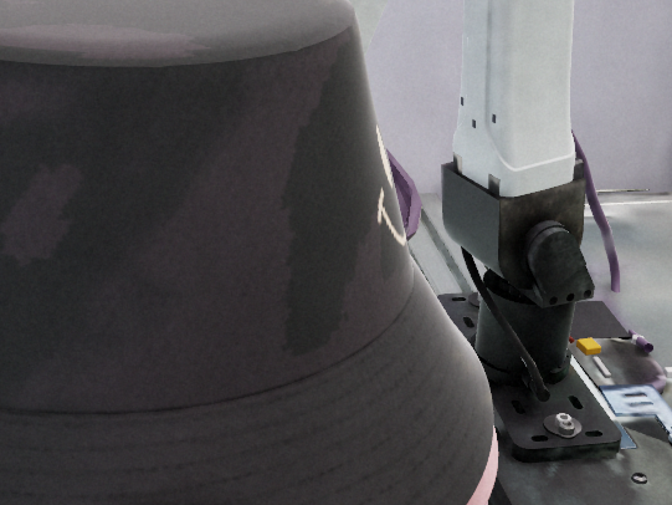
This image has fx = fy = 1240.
Is the spot at pixel (x=61, y=304) at less than 5 inches from the camera?
No
Depth reading at the spot at pixel (x=466, y=376)?
I'd say 14.9 inches.
Out of the spot at pixel (x=465, y=157) and the spot at pixel (x=148, y=491), which one is the farther away?
Farther: the spot at pixel (x=465, y=157)
What's the distance to the spot at pixel (x=319, y=335) from the camera position?
Looks like 12.4 inches.
